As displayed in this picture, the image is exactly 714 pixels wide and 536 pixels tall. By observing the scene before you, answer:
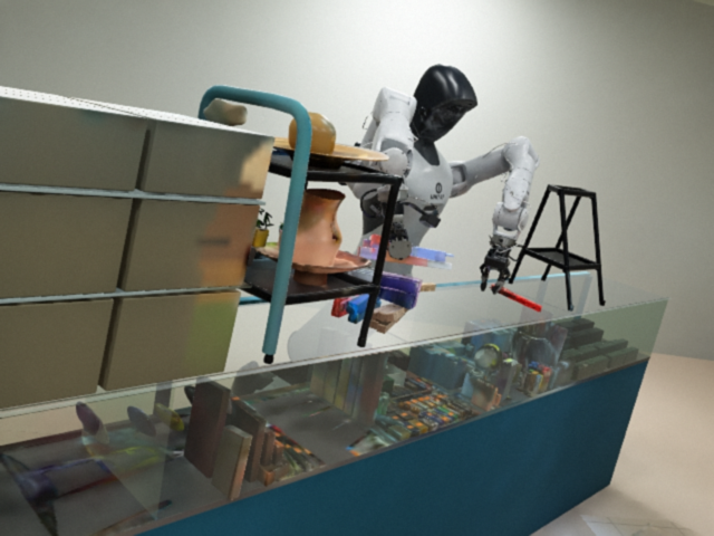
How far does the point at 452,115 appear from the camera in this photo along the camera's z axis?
2.182 meters

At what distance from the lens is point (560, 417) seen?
2436mm

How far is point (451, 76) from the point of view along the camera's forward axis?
2.143 meters

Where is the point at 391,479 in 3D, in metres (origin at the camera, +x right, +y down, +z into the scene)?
(0.089, 0.553, 1.746)

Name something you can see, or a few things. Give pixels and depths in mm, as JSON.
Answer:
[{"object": "black rack", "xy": [551, 255], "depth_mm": 2564}, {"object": "golden-brown round dish", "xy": [364, 153], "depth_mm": 1498}, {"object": "copper-brown round dish", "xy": [351, 261], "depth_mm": 1532}]

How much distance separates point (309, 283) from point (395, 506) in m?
0.721

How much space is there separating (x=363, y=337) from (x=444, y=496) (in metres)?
0.733

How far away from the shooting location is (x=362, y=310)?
1722 mm

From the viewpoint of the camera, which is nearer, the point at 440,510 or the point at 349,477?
the point at 349,477

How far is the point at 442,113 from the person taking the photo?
216.6 centimetres

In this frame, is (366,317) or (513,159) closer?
(366,317)

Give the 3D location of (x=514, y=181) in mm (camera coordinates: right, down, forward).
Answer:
(518, -284, 2191)

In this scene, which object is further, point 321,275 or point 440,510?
point 440,510

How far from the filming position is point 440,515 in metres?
1.999

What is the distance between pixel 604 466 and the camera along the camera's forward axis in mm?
2962

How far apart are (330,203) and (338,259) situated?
0.163 metres

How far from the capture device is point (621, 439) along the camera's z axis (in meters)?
3.028

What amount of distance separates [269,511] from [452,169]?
146.9 centimetres
